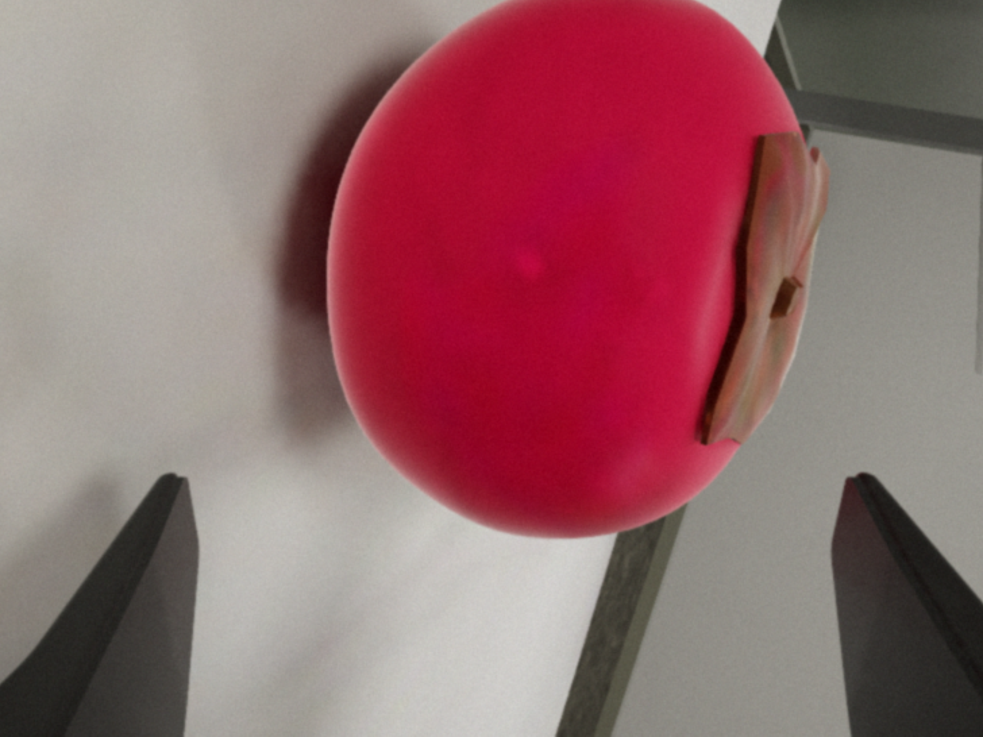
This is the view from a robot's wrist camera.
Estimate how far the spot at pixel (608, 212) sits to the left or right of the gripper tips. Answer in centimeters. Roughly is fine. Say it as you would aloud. Right by one centimetre
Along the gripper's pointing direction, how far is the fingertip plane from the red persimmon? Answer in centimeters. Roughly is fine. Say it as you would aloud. One centimetre
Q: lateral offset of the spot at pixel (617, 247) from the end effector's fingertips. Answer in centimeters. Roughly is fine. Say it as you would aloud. Right by one centimetre
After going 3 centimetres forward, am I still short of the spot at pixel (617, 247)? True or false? False
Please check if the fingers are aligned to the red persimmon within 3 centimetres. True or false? True
